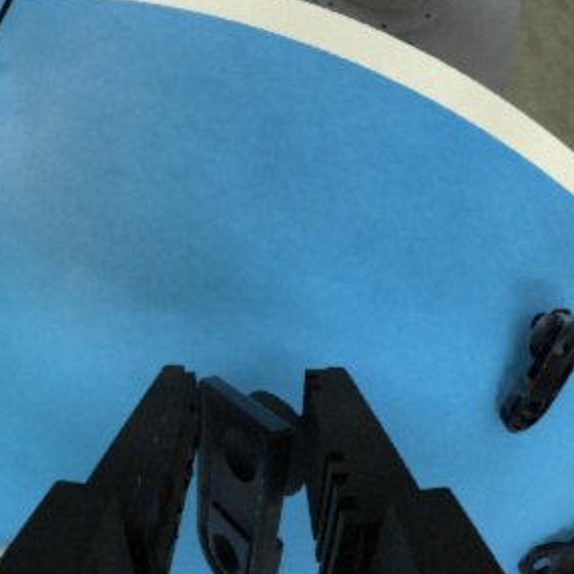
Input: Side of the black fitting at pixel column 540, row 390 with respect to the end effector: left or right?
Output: Right
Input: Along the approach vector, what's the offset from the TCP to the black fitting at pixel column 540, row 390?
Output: About 0.027 metres
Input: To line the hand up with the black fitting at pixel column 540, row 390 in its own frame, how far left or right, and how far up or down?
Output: Right by 0.089 metres, down by 0.013 metres
